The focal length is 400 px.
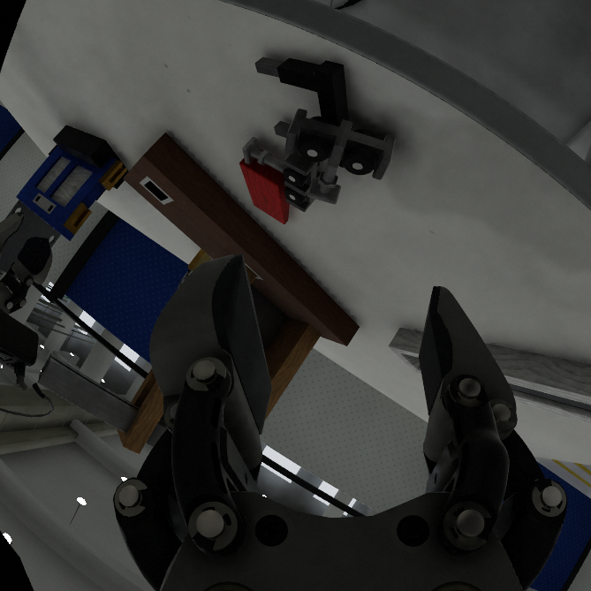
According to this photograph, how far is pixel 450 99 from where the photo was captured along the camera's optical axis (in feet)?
0.380

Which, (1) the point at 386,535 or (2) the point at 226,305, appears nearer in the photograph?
(1) the point at 386,535

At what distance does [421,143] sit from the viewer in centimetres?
14.1

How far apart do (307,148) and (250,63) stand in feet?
0.184

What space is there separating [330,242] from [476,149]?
154 mm

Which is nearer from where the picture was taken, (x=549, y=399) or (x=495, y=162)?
(x=495, y=162)

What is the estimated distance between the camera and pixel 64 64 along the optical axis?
10.31 inches

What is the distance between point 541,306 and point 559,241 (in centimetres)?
5.3

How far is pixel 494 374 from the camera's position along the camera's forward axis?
0.304ft

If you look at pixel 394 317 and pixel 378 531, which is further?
pixel 394 317

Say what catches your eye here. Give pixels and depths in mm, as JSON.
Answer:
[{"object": "door", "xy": [70, 197], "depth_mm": 387}, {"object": "wooden structure", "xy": [215, 213], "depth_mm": 300}, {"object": "long grey beam", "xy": [112, 412], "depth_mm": 312}, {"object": "handle", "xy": [335, 91], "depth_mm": 135}, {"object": "grey wheeled toy", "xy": [319, 141], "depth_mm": 142}]

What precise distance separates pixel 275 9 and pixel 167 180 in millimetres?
176

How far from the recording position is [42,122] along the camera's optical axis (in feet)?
1.536

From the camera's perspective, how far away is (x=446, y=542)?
5.4 cm

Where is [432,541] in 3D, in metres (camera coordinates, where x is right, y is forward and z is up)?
(0.023, 0.058, -0.043)

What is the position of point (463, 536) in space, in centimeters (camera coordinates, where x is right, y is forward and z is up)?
(2.7, 5.3, -4.0)

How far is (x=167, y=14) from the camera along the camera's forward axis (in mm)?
154

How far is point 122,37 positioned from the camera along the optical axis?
190mm
